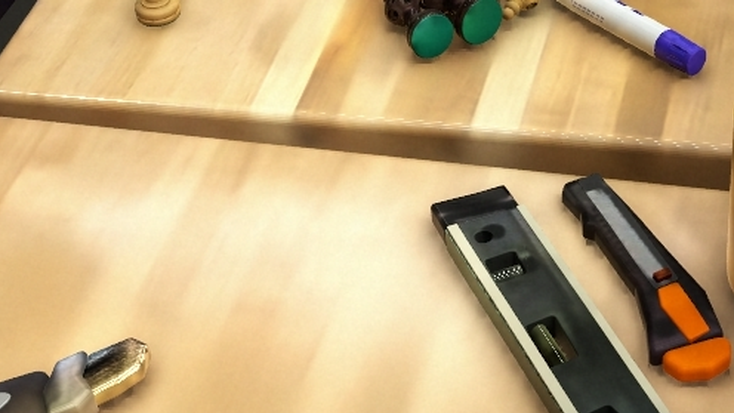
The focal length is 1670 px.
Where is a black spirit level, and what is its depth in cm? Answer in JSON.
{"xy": [605, 379], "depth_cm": 75.9}
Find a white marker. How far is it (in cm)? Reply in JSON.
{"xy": [644, 28], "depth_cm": 95.6}
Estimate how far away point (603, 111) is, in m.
0.932
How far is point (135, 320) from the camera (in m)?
0.849
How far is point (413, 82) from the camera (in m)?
0.974
